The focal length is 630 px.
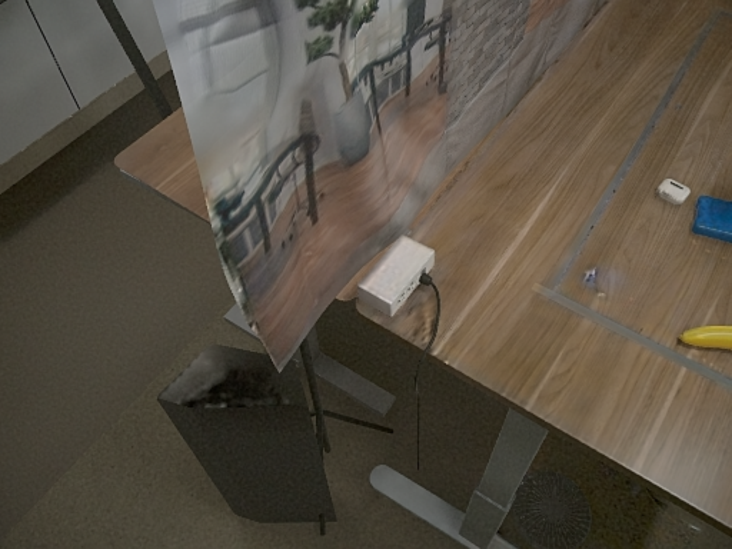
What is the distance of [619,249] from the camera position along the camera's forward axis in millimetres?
1166

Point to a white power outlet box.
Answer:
[411, 263]

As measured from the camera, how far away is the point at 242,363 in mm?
1210

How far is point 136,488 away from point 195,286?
713 mm

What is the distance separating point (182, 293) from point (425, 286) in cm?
132.9

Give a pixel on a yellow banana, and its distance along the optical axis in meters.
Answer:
(719,332), 1.014 meters

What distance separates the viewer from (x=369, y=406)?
1914mm

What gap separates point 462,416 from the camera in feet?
6.270

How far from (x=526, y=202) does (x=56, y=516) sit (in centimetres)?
153.5

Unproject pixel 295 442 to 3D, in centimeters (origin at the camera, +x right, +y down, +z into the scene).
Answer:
(-14.4, 34.2, 129.0)

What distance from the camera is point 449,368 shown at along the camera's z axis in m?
1.042

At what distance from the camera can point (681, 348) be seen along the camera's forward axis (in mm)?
1038

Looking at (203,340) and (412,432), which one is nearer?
(412,432)

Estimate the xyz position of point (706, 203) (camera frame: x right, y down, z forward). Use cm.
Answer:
(64.1, -13.3, 119.3)

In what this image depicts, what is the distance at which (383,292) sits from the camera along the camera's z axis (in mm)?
1071

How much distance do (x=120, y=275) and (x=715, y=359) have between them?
6.321 feet

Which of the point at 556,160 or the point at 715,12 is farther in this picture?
the point at 715,12

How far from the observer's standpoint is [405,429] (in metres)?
1.894

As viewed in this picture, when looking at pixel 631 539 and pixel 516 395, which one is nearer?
pixel 516 395
